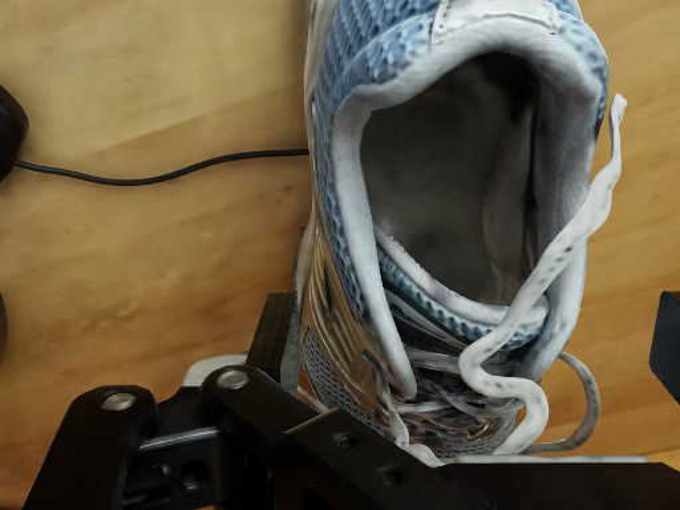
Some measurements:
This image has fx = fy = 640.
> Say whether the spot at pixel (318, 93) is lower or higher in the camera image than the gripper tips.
higher
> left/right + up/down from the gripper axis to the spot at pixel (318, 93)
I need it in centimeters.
4.0 cm to the left and 5.0 cm up
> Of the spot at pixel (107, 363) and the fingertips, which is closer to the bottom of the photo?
the spot at pixel (107, 363)
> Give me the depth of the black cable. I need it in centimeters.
26.7 cm
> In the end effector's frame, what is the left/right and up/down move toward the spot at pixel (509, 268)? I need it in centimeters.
2.8 cm to the right and 1.6 cm down
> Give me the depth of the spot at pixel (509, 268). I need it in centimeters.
23.5 cm
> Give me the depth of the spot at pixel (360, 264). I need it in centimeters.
17.5 cm
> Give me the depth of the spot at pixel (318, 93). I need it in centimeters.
18.0 cm
